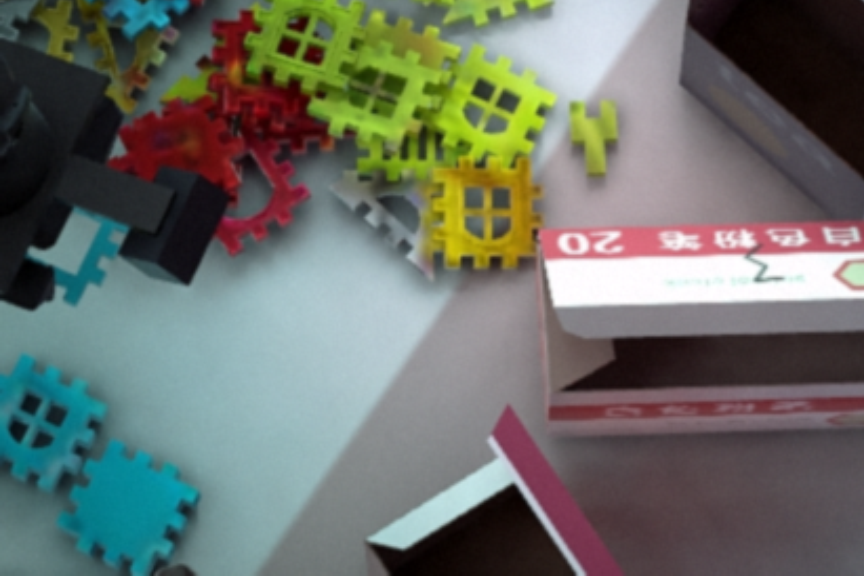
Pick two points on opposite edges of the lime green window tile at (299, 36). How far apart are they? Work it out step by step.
Physical size ~ 5.2 cm
Opposite edges: (254, 22), (359, 55)
Apparent size = sqrt((359 - 254)**2 + (55 - 22)**2) = 110 px
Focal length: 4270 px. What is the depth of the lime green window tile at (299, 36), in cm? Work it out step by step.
Distance = focal length * physical size / apparent size = 4270 * 5.2 / 110 = 201.9 cm
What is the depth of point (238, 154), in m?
1.94
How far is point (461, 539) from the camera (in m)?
1.92
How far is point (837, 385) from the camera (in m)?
1.88
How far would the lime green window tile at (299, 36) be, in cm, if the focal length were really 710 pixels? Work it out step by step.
Distance = focal length * physical size / apparent size = 710 * 5.2 / 110 = 33.6 cm
